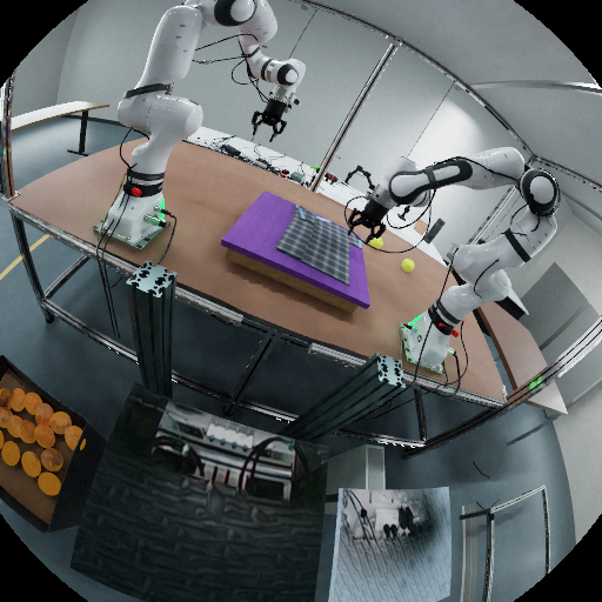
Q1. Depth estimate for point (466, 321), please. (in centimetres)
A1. roughly 122.9 cm

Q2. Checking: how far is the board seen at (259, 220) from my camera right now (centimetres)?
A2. roughly 82.1 cm

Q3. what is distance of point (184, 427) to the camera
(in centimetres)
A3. roughly 53.8 cm

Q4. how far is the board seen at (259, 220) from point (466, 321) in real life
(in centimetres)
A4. roughly 121.8 cm

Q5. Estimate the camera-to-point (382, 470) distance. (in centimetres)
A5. roughly 87.4 cm

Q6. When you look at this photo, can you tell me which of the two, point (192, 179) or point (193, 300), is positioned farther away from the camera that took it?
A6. point (192, 179)

